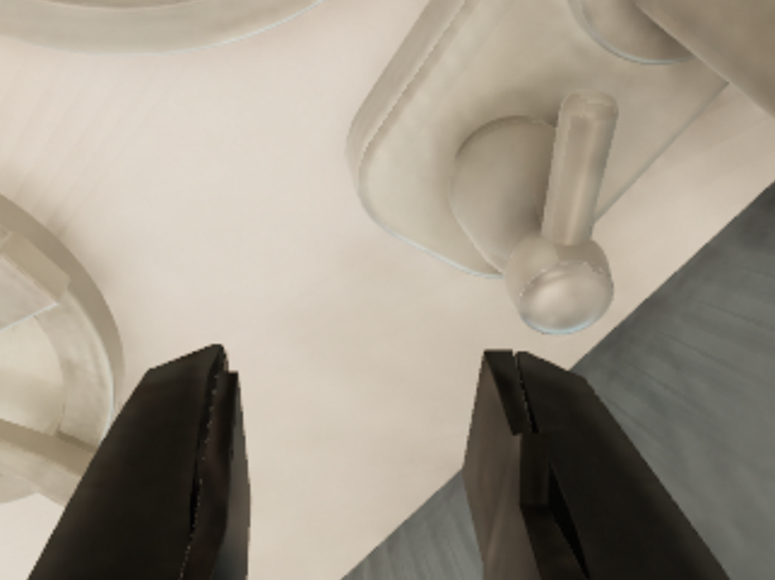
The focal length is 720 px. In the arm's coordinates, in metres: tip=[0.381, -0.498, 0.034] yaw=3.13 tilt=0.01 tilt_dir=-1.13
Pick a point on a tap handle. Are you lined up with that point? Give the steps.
Tap handle: pixel (537, 191)
Where the gripper would land: (347, 143)
Gap right in the image ≈ 0.033 m
Gap up in the image ≈ 0.009 m (as if seen from straight overhead; perspective puts the point's pixel below the landing spot)
Image right, in the arm's axes = (cos(yaw), sin(yaw)) = (cos(3.13), sin(3.13)) = (-1.000, 0.012)
Image up, in the arm's axes = (-sin(yaw), cos(yaw)) = (-0.012, -1.000)
Move = gap right * image right + gap up * image up = 0.033 * (-1.000, 0.012) + 0.009 * (-0.012, -1.000) = (-0.033, -0.009) m
Target = tip + move = (0.381, -0.498) + (-0.033, -0.009) = (0.348, -0.507) m
Distance to move = sqrt((-0.033)^2 + (-0.009)^2) = 0.034 m
Lined up (within 0.02 m)? 0.034 >= 0.02, so no
